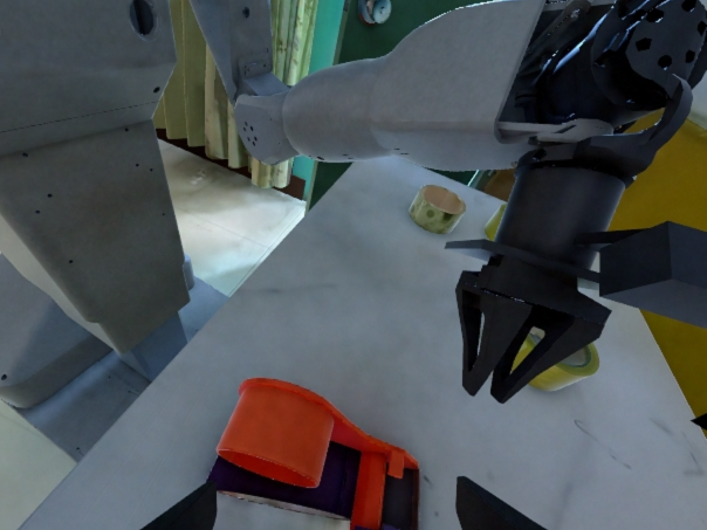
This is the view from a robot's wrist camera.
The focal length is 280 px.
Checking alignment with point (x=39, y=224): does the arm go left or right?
Easy: left.

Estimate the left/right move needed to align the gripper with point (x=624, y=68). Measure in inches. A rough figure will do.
6 inches right to line up with point (x=624, y=68).

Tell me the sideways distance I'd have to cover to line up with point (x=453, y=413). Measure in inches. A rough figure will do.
Should be 5 inches right.

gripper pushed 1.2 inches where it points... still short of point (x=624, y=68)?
Yes

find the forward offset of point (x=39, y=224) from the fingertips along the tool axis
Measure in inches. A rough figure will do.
That'd be 8 inches.

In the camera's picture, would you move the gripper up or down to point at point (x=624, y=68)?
Up, toward point (x=624, y=68).

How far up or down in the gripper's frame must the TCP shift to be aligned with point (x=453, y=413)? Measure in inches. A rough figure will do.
It's 3 inches down.

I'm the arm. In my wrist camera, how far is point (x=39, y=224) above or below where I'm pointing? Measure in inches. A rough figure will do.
Just 5 inches up.

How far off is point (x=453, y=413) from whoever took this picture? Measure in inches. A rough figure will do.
I'd say 11 inches.

